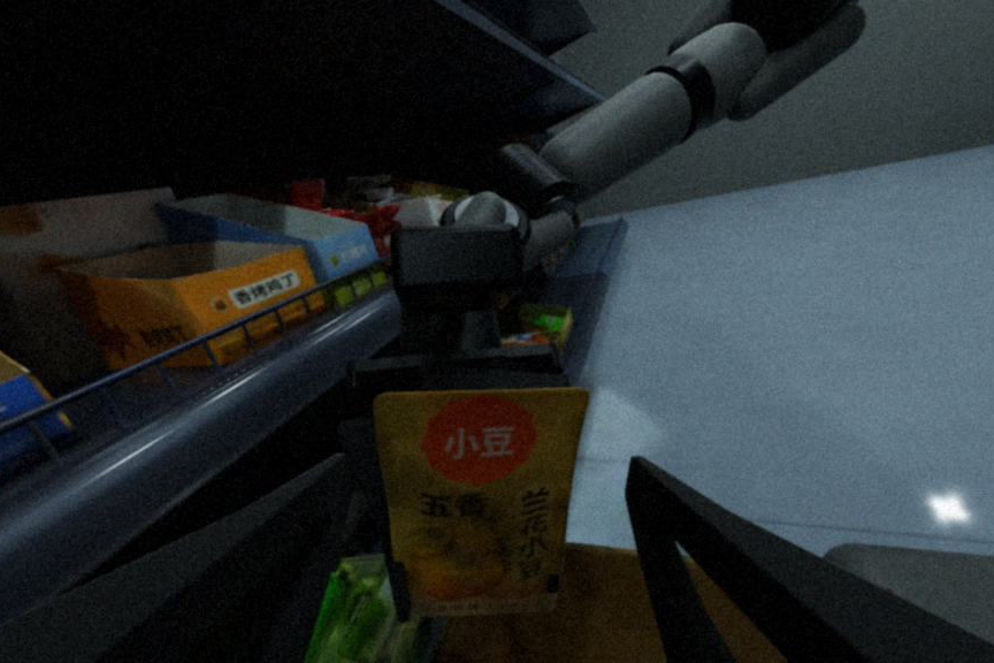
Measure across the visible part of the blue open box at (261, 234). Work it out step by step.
Real size ≈ 22.9 cm
Opposite edges: (157, 211), (373, 260)
Apparent size = √((373 - 157)² + (260 - 211)²) = 221 px
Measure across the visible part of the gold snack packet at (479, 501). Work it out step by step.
Real size ≈ 6.4 cm
Opposite edges: (387, 504), (569, 500)
Apparent size = √((569 - 387)² + (504 - 500)²) = 182 px
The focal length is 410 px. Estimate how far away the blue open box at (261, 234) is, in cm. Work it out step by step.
Depth = focal length × real size / apparent size = 410 × 22.9 / 221 = 42.5 cm
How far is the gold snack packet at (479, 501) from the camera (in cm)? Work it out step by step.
Depth = focal length × real size / apparent size = 410 × 6.4 / 182 = 14.4 cm
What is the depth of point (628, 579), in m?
0.268
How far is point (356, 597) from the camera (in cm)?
46.5
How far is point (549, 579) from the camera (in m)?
0.167
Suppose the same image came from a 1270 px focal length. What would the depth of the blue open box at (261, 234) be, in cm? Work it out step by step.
Depth = focal length × real size / apparent size = 1270 × 22.9 / 221 = 131.6 cm
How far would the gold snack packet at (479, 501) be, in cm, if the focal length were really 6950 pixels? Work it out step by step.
Depth = focal length × real size / apparent size = 6950 × 6.4 / 182 = 244.4 cm
